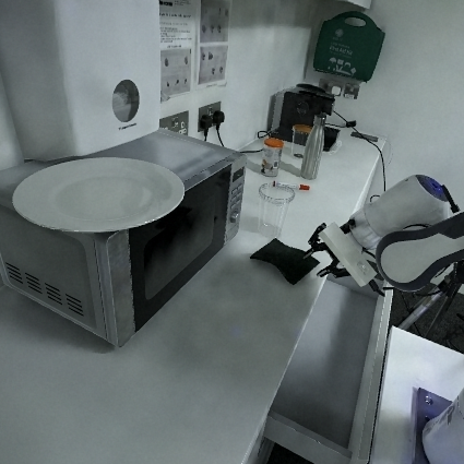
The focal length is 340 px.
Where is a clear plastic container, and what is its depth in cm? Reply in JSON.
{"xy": [282, 195], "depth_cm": 99.9}
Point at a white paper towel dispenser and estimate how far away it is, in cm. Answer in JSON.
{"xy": [38, 13], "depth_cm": 50.5}
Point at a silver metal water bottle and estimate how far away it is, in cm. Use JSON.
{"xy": [317, 143], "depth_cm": 129.0}
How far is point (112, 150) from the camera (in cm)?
73.1
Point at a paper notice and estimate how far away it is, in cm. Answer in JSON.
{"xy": [219, 30], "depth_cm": 111.4}
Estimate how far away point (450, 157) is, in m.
1.995
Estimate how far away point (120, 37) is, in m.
0.602
